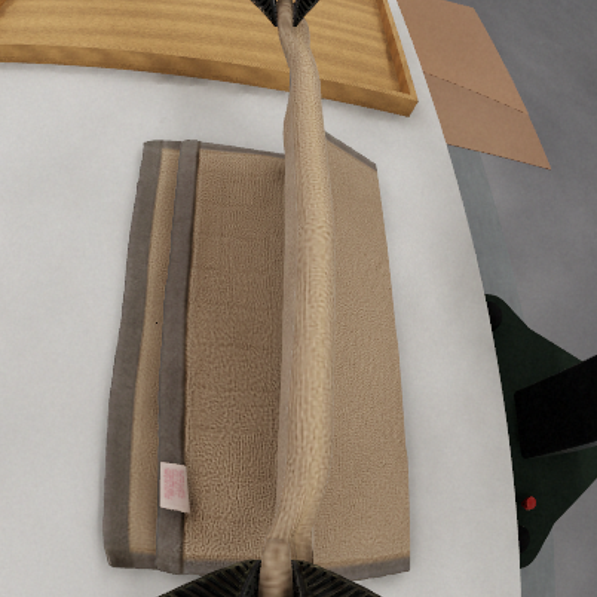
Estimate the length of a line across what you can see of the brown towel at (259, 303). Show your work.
True span ~ 19.6 cm
Opposite edges: (122, 303), (393, 303)
Span in pixels = 393 - 122 = 271 px
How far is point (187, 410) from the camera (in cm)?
27.8
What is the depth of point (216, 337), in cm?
30.5
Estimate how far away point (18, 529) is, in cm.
22.1
